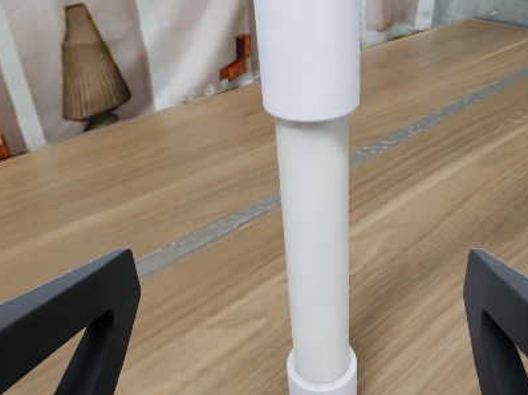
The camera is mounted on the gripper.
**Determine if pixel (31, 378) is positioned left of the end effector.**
yes

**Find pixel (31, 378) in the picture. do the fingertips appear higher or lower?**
higher

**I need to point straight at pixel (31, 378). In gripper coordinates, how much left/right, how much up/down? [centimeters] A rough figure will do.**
left 16 centimeters / down 16 centimeters

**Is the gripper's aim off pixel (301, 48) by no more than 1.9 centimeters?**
no

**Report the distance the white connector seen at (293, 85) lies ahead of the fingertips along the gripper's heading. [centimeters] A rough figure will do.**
6 centimeters

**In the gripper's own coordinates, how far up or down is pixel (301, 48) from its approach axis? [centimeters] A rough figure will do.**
up 4 centimeters

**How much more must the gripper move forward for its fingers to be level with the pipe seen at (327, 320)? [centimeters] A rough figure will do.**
6 centimeters

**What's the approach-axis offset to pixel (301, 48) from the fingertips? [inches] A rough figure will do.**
2 inches

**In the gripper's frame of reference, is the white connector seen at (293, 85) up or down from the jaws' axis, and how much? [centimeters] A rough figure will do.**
up 3 centimeters

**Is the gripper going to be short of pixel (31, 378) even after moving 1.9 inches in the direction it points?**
yes

